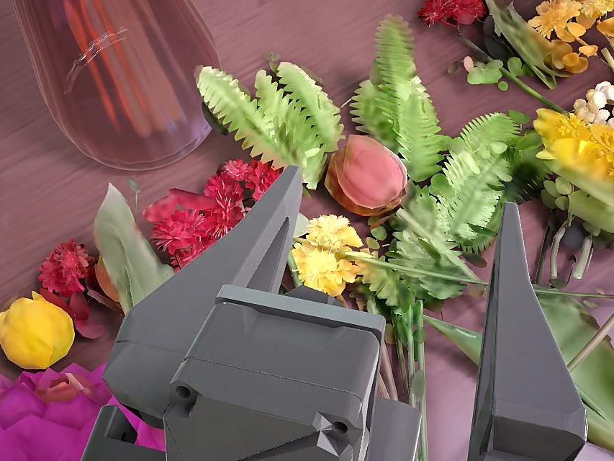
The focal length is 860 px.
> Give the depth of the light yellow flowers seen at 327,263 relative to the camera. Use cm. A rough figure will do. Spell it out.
forty-six centimetres
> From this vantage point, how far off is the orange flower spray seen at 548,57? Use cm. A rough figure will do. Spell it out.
fifty-two centimetres
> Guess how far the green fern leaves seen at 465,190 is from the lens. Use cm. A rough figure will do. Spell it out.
forty-eight centimetres
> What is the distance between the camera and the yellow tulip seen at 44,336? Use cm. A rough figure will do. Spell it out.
forty-six centimetres
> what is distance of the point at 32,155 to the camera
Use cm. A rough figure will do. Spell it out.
fifty-two centimetres
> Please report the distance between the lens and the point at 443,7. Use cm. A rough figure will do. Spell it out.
fifty-two centimetres
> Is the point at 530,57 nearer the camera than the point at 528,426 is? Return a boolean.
false
